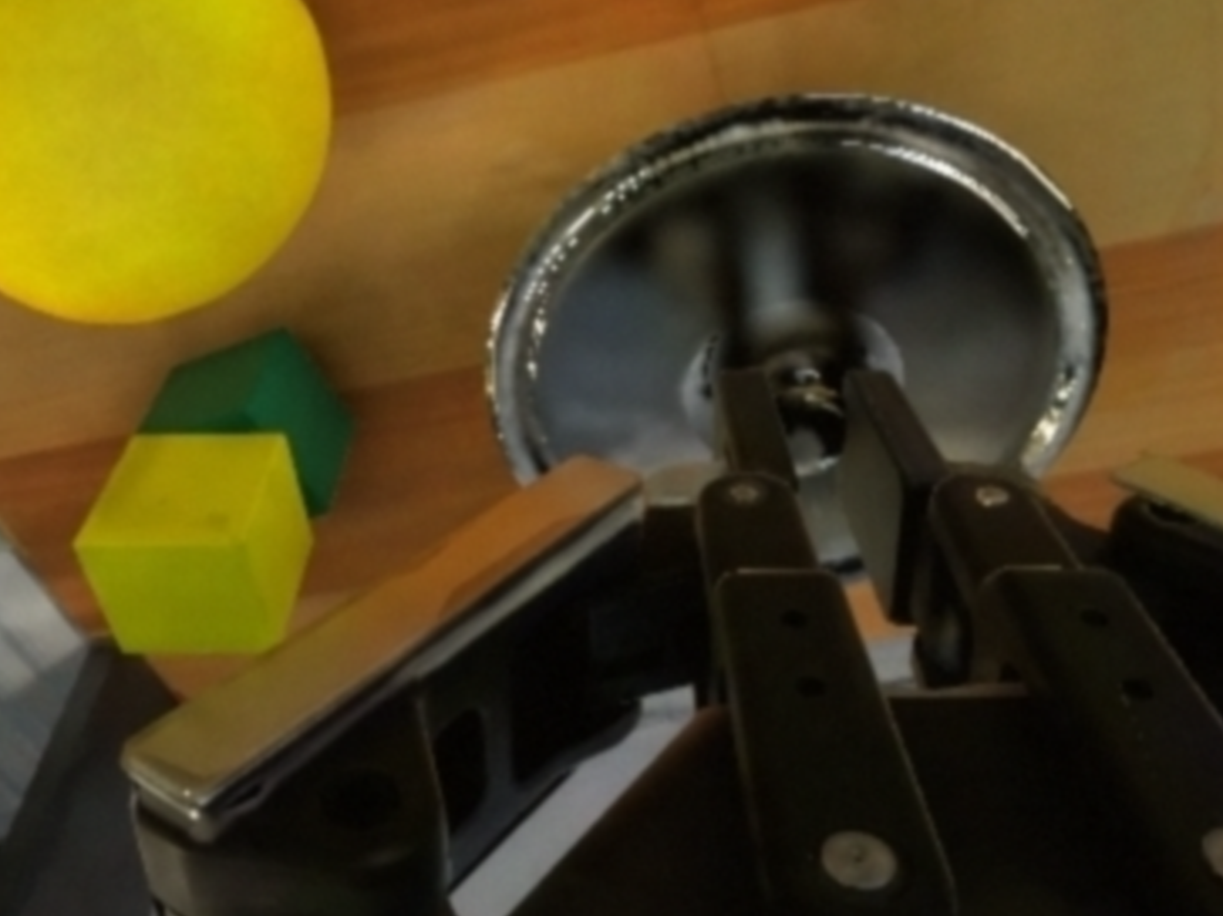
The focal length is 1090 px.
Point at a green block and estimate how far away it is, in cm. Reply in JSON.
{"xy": [240, 395], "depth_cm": 20.9}
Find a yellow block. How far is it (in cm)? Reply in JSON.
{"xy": [220, 570], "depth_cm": 18.7}
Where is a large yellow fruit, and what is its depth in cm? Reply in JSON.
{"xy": [112, 55], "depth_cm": 14.2}
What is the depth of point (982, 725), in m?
0.092
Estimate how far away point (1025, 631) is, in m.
0.095
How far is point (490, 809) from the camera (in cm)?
10.8
